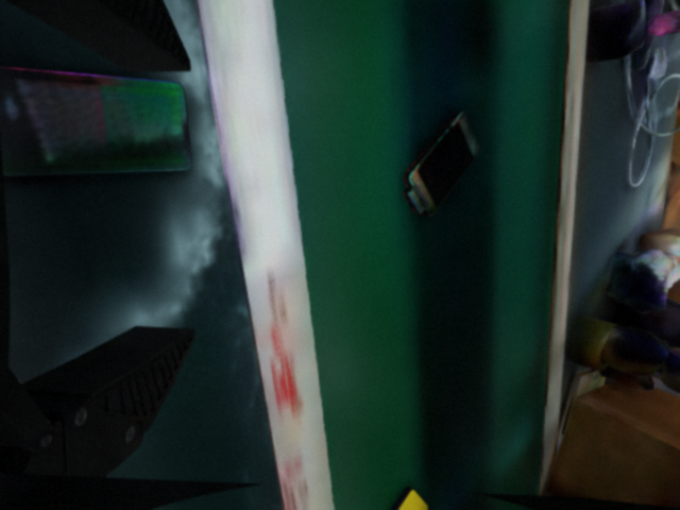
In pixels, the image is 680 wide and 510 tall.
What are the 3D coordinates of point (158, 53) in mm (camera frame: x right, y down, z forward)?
(-66, -73, 151)

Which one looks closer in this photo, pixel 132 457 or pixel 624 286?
pixel 132 457

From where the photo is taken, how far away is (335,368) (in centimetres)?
35.6

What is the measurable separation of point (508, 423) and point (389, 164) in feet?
1.397

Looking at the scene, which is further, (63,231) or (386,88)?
(386,88)

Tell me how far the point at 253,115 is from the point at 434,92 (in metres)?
0.183

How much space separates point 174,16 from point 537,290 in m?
0.515

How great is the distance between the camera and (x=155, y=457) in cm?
27.7

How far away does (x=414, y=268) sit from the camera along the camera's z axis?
397 mm

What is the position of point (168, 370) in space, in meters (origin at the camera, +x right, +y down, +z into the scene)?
(-0.067, 0.045, 0.162)

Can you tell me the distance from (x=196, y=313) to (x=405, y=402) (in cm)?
24.7

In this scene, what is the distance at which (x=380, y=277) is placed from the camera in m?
0.371

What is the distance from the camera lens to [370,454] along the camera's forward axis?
0.405 meters

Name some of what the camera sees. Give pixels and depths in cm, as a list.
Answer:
- white rail (278,352): 31.3 cm
- white purple bag (642,285): 65.2 cm

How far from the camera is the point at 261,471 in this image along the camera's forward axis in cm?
33.3

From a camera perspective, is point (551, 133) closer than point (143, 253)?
No

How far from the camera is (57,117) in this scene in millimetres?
208

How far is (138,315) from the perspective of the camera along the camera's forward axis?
0.834 ft
